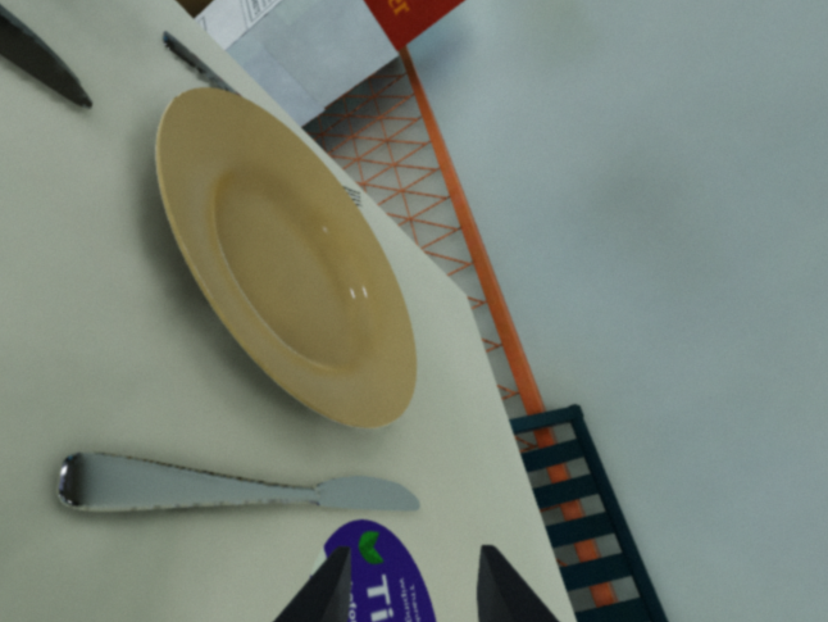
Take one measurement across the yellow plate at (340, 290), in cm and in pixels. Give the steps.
Physical size ≈ 21.0 cm
Edge pixels: (177, 96), (394, 421)
Size in the image = √((394 − 177)² + (421 − 96)²) = 391 px
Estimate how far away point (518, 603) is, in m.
0.076
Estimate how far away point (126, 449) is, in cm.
16.3
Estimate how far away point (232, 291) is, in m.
0.212
